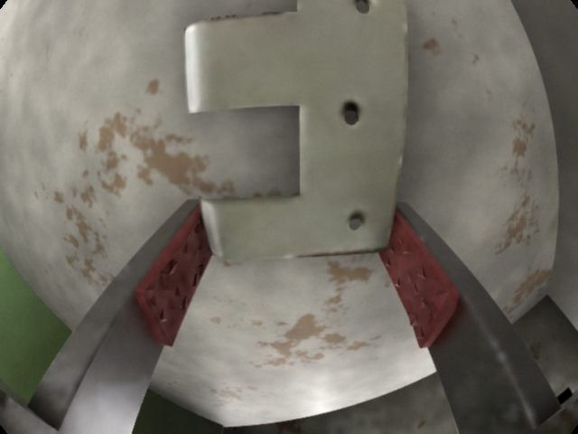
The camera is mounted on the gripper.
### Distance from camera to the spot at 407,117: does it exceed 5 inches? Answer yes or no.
no

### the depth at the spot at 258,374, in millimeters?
147 millimeters

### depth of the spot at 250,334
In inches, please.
4.9 inches

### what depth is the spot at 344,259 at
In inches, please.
4.0 inches

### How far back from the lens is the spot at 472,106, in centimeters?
7.0 centimeters

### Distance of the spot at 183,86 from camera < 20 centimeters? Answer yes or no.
yes

